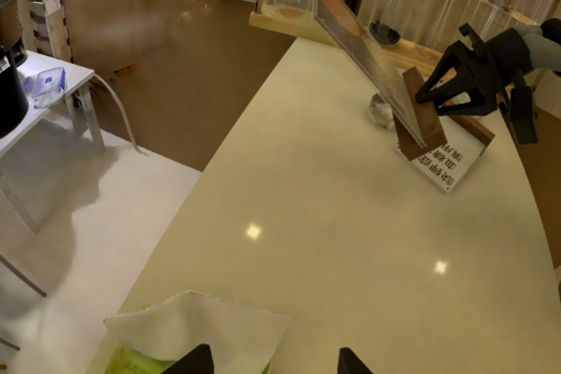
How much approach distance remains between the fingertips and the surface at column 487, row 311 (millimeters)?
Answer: around 206 millimeters
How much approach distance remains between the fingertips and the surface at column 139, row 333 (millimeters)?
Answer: around 65 millimeters
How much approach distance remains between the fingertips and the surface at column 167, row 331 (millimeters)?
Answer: around 71 millimeters
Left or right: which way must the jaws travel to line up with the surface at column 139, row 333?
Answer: left
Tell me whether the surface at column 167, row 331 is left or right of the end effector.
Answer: left
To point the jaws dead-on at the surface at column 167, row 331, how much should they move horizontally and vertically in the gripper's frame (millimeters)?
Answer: 76 millimeters to the left, 60 millimeters down
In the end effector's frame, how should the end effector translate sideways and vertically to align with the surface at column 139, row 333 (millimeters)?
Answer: 95 millimeters to the left, 61 millimeters down
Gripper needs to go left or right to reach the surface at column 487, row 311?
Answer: right
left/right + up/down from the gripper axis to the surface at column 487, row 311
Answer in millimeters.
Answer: 262 millimeters to the right, 180 millimeters down
